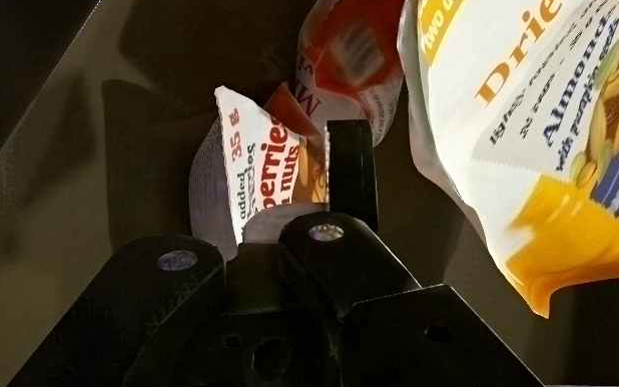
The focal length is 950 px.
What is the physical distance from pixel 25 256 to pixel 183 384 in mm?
118

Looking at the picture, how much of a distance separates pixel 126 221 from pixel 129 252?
5.62 inches

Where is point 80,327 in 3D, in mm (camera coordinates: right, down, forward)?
(-24, 14, 103)

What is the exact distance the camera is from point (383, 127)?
30.6 centimetres

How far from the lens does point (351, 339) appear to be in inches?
3.88

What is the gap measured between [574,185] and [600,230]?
40mm

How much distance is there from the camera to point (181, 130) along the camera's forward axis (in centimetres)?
27.5

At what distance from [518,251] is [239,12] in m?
0.147

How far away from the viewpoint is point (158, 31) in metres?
0.260

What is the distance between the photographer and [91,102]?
0.785 feet

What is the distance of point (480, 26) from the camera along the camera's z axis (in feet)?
0.841

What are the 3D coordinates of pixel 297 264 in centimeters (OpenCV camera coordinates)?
(-0.1, 0.8, 11.4)

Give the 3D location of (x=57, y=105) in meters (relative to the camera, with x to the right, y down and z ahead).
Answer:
(-0.060, -0.021, 0.229)

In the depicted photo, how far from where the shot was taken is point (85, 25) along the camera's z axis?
0.234 m

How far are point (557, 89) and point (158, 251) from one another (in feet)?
0.792

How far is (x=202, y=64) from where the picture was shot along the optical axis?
0.281 m

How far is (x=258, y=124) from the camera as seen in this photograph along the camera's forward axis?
25.0 cm
